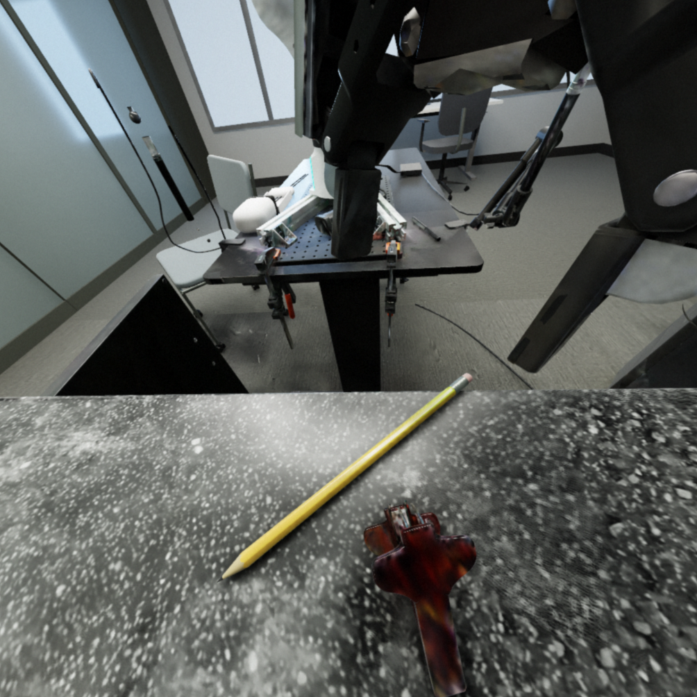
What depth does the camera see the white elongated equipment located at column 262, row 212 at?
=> approximately 65.5 cm
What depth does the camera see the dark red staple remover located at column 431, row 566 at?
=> approximately 9.0 cm
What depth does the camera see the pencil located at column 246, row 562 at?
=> approximately 12.1 cm
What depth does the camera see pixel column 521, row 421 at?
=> approximately 16.3 cm
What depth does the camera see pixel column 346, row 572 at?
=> approximately 12.1 cm
